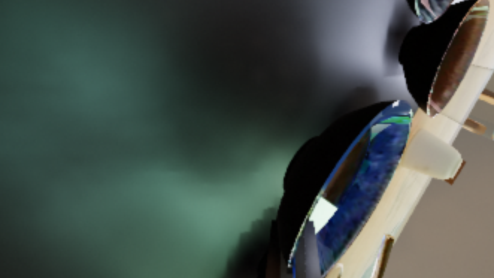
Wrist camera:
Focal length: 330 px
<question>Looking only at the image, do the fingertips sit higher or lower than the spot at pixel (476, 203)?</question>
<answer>lower</answer>
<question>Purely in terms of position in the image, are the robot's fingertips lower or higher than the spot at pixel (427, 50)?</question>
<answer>lower</answer>
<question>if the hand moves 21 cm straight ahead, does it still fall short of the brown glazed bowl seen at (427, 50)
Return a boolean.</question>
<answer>false</answer>
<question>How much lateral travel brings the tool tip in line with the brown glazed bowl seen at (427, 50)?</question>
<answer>right by 8.5 cm</answer>
